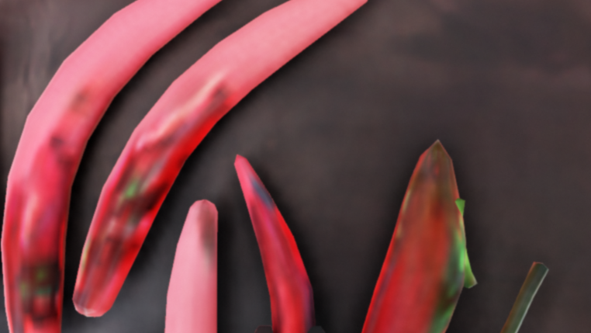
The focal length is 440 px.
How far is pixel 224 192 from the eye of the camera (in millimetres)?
139

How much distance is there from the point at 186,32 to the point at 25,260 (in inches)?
3.34

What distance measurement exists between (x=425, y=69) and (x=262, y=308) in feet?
0.287

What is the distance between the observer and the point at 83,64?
12.7 cm

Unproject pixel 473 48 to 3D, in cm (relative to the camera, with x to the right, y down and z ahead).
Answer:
(5.2, -3.5, 13.3)

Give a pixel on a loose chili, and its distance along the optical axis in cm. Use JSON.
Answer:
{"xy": [292, 280], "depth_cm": 12.4}

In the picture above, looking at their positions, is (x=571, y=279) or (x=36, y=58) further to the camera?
(x=36, y=58)

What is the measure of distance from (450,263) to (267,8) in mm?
92

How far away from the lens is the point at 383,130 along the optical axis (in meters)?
0.135

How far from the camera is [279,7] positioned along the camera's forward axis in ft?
0.405

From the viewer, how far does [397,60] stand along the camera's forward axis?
135mm

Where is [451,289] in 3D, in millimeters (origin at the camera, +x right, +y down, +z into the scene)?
(38, 31, 111)

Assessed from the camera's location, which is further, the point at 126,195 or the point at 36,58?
the point at 36,58

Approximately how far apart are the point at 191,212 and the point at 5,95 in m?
0.083

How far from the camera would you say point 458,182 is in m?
0.132

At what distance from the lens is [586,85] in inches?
5.09

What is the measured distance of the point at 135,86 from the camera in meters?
0.144

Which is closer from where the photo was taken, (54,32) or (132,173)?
(132,173)
